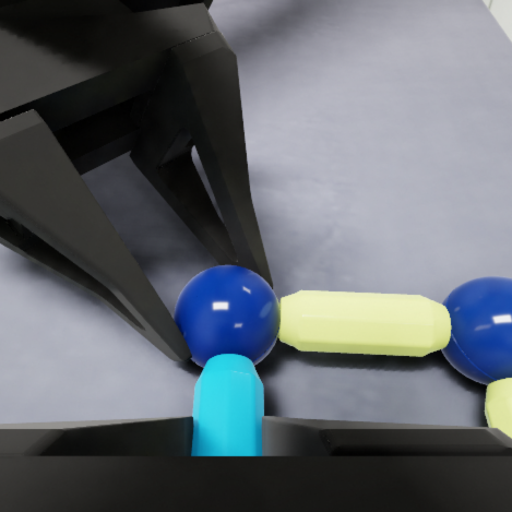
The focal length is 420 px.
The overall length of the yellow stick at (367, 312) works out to 5.1 cm.
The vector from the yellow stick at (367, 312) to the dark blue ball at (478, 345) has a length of 3.2 cm.
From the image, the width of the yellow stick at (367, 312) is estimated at 1.9 cm.
